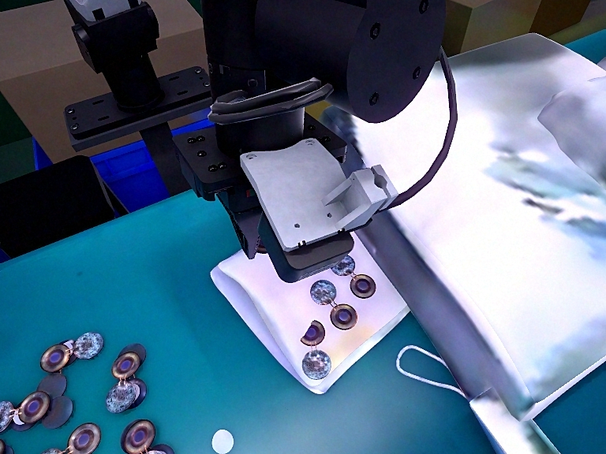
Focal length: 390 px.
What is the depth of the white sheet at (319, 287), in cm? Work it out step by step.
Actual size ≈ 13.7 cm
Edge pixels: (258, 338), (367, 250)
Apparent size = sqrt((367 - 258)^2 + (338 - 250)^2) = 140 px
Distance from the camera = focal length * actual size / apparent size = 390 * 13.7 / 140 = 38.2 cm
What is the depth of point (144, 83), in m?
0.502
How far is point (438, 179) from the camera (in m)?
0.350
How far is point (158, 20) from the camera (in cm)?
108.4
